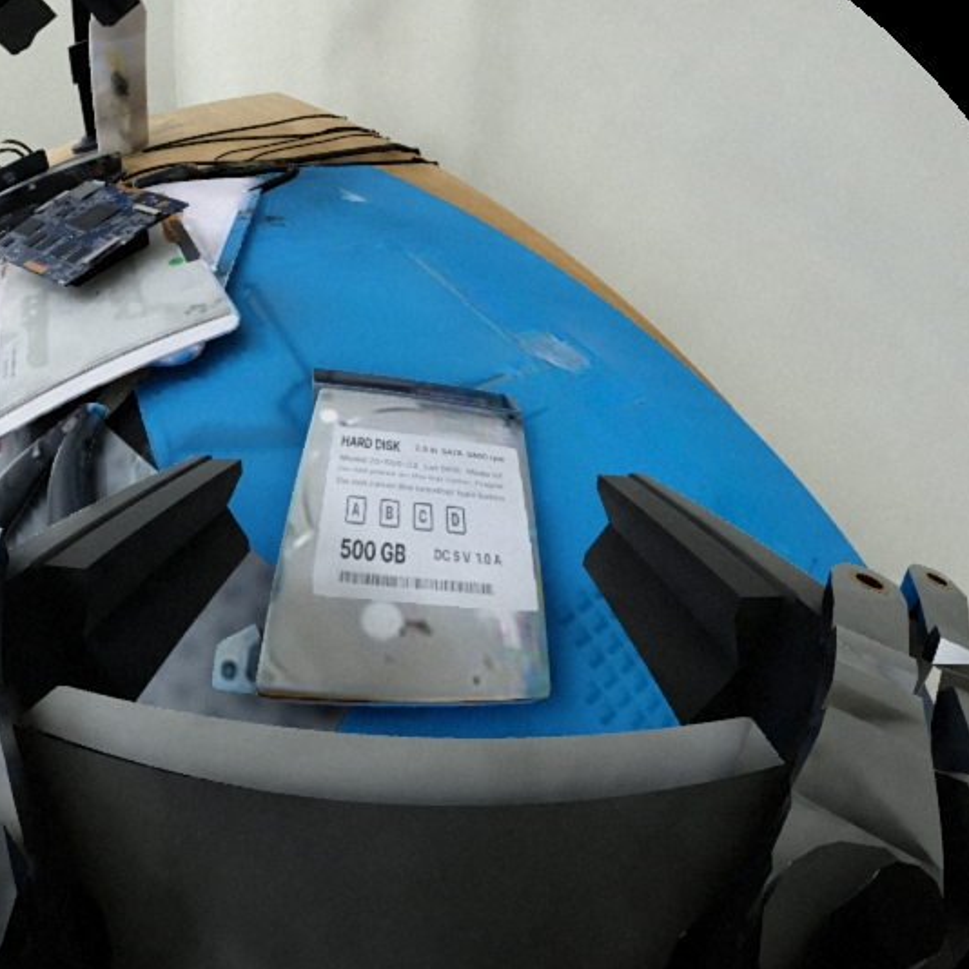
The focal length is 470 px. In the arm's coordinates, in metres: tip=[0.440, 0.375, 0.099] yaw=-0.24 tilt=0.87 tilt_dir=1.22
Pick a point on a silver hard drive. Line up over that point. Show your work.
Silver hard drive: at (445, 498)
Spot straight below the gripper: (407, 532)
Gap right in the image ≈ 0.010 m
Gap up in the image ≈ 0.013 m
Image right, in the arm's axes = (cos(yaw), sin(yaw)) = (cos(-0.24), sin(-0.24)) = (0.971, -0.238)
Image up, in the arm's axes = (-sin(yaw), cos(yaw)) = (0.238, 0.971)
Move = gap right · image right + gap up · image up = 0.010 · (0.971, -0.238) + 0.013 · (0.238, 0.971) = (0.013, 0.010) m
Target = tip + move = (0.440, 0.375) + (0.013, 0.010) = (0.453, 0.385) m
Distance to move = √(0.013² + 0.010²) = 0.016 m
Lined up to begin with (within 0.02 m)? 0.016 < 0.02, so yes
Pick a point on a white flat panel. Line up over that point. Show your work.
White flat panel: at (118, 322)
Spot straight below the gripper: (407, 532)
Gap right in the image ≈ -0.120 m
Gap up in the image ≈ 0.075 m
Image right, in the arm's axes = (cos(yaw), sin(yaw)) = (cos(-0.24), sin(-0.24)) = (0.971, -0.238)
Image up, in the arm's axes = (-sin(yaw), cos(yaw)) = (0.238, 0.971)
Move = gap right · image right + gap up · image up = -0.120 · (0.971, -0.238) + 0.075 · (0.238, 0.971) = (-0.099, 0.101) m
Target = tip + move = (0.440, 0.375) + (-0.099, 0.101) = (0.341, 0.476) m
Distance to move = √((-0.099)² + 0.101²) = 0.141 m
Lined up to begin with (within 0.02 m)? 0.141 ≥ 0.02, so no
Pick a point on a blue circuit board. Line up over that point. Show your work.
Blue circuit board: at (40, 245)
Spot straight below the gripper: (407, 532)
Gap right in the image ≈ -0.182 m
Gap up in the image ≈ 0.112 m
Image right, in the arm's axes = (cos(yaw), sin(yaw)) = (cos(-0.24), sin(-0.24)) = (0.971, -0.238)
Image up, in the arm's axes = (-sin(yaw), cos(yaw)) = (0.238, 0.971)
Move = gap right · image right + gap up · image up = -0.182 · (0.971, -0.238) + 0.112 · (0.238, 0.971) = (-0.150, 0.152) m
Target = tip + move = (0.440, 0.375) + (-0.150, 0.152) = (0.290, 0.527) m
Distance to move = √((-0.150)² + 0.152²) = 0.214 m
Lined up to begin with (within 0.02 m)? 0.214 ≥ 0.02, so no
